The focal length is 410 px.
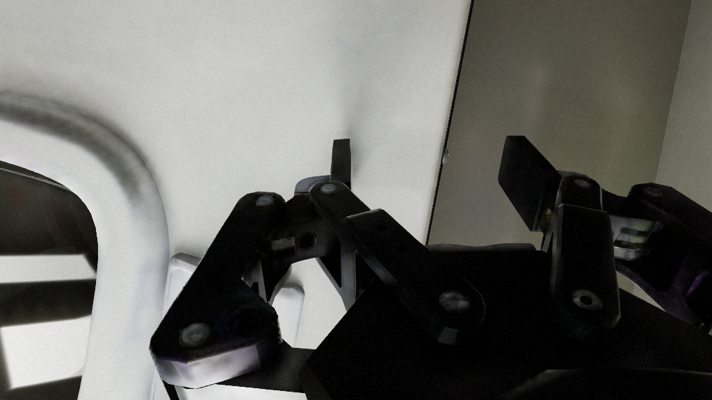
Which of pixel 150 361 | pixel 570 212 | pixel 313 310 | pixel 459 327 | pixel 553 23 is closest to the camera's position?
pixel 459 327

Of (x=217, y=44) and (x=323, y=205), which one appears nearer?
(x=323, y=205)

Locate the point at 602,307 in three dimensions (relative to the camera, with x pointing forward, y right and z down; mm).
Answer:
(76, 46, 20)

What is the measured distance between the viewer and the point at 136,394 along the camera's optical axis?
7.69 inches

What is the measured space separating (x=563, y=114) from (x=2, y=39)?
75.7cm

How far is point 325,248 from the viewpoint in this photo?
12.6cm

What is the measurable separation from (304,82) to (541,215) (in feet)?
0.36

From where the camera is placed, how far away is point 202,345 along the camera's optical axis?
0.245ft

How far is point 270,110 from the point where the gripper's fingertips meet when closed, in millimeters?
71

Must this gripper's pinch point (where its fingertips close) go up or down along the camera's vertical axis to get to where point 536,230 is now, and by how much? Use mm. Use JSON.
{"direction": "down", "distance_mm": 30}

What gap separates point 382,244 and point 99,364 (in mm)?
176

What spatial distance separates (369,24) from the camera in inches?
6.72

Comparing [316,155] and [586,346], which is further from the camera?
[316,155]

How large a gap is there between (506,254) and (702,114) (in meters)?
0.85

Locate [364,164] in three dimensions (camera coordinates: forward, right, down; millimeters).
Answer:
(171, 4, -15)

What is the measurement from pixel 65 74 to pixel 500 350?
0.25m

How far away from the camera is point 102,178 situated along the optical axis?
19.7 cm

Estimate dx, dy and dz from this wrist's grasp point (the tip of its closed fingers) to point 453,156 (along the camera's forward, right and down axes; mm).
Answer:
(520, 136, -54)

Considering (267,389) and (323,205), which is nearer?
(267,389)

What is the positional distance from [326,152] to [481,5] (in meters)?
0.63

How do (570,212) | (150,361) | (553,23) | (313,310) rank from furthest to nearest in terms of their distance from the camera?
(553,23)
(150,361)
(313,310)
(570,212)

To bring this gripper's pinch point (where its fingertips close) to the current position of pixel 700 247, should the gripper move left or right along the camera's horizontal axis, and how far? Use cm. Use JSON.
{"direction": "right", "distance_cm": 5.7}

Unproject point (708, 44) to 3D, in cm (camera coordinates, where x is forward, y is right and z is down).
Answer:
(72.6, 62.1, -27.5)

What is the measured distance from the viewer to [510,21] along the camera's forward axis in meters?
0.70

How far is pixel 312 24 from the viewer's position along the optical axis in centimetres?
17.8

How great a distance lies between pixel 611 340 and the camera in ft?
0.25

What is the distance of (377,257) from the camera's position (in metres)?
0.09
